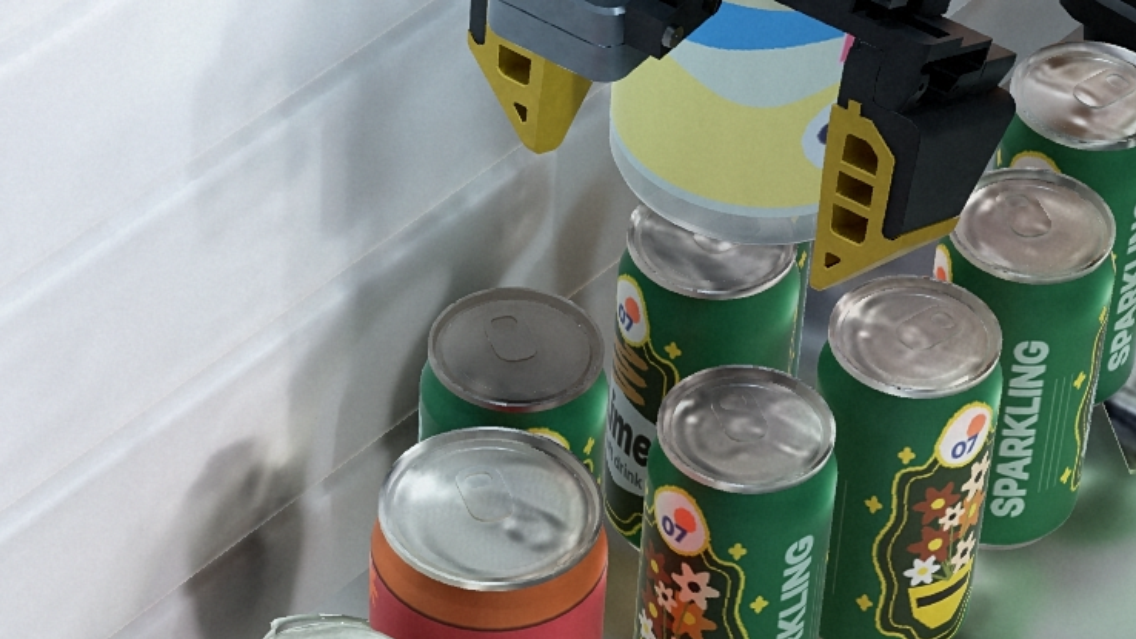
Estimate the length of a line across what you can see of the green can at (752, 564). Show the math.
True size ≈ 5.6 cm
Opposite edges: (640, 555), (826, 570)
Apparent size = √((826 - 640)² + (570 - 555)²) = 187 px
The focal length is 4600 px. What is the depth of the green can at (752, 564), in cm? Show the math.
Depth = focal length · true size / apparent size = 4600 · 5.6 / 187 = 137.8 cm
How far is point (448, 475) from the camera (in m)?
1.320
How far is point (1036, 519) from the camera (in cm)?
148.5
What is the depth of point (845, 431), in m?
1.389
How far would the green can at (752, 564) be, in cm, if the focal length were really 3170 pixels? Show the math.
Depth = focal length · true size / apparent size = 3170 · 5.6 / 187 = 94.9 cm
